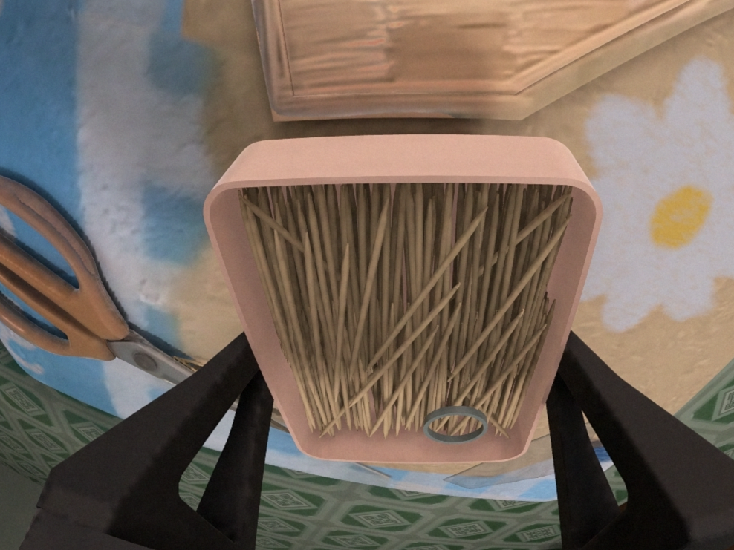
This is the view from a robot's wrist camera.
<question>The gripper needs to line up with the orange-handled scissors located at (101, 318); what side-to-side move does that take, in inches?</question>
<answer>For the orange-handled scissors located at (101, 318): 5.8 in left.</answer>
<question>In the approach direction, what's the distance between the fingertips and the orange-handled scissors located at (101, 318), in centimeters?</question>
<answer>3.1 cm in the pointing direction.</answer>
